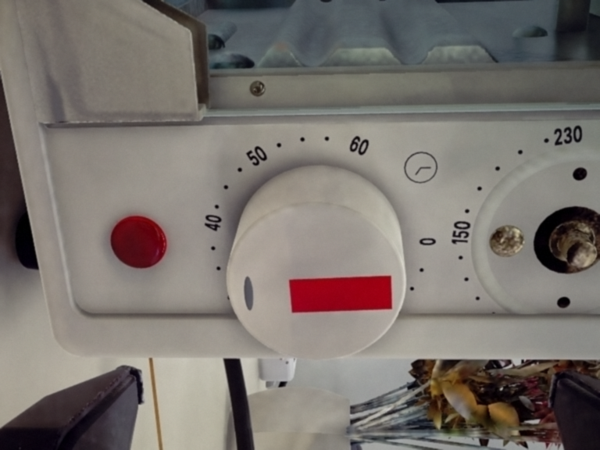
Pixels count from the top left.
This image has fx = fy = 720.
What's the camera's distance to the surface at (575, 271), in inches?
The z-distance from the camera to the surface at (575, 271) is 5.9 inches.
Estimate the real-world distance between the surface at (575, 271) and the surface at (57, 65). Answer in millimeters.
The real-world distance between the surface at (575, 271) and the surface at (57, 65) is approximately 113 millimeters.
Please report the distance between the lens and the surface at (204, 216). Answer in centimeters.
In camera coordinates, the surface at (204, 216) has a depth of 15.1 centimeters.
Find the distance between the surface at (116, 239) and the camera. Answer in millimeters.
Measured from the camera, the surface at (116, 239) is 152 millimeters away.
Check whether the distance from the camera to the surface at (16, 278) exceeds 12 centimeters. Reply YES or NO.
YES
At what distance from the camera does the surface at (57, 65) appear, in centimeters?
From where the picture was taken, the surface at (57, 65) is about 13.7 centimeters away.
